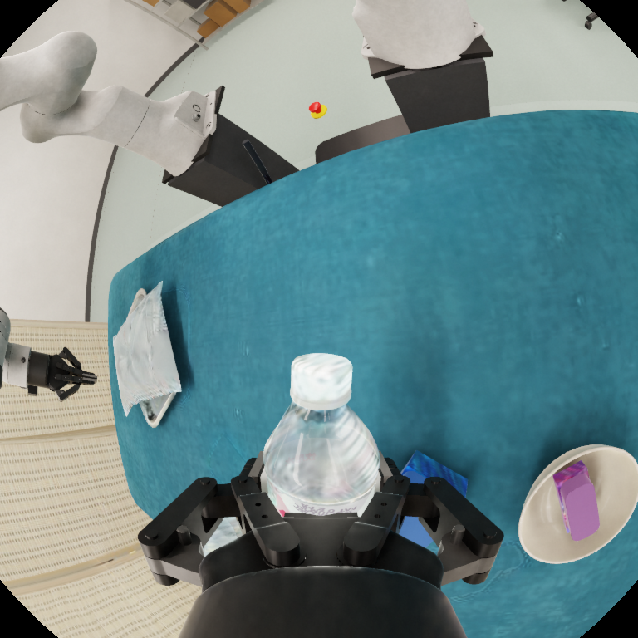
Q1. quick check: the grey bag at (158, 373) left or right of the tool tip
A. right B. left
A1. B

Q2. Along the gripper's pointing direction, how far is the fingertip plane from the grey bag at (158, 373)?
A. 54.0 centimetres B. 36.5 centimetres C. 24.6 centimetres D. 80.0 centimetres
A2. C

